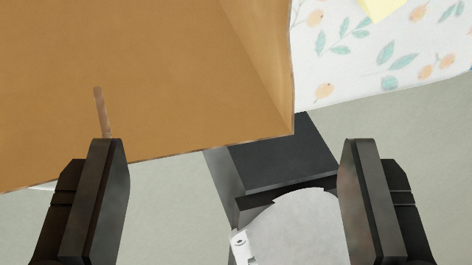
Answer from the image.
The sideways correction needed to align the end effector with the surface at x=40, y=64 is 8.6 cm to the left.
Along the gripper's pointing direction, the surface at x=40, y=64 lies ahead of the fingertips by 8.9 cm.
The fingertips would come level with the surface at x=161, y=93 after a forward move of 6.3 cm.
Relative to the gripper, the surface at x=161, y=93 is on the left.
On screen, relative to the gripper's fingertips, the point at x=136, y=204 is lower.
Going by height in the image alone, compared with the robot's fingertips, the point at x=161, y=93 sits higher.
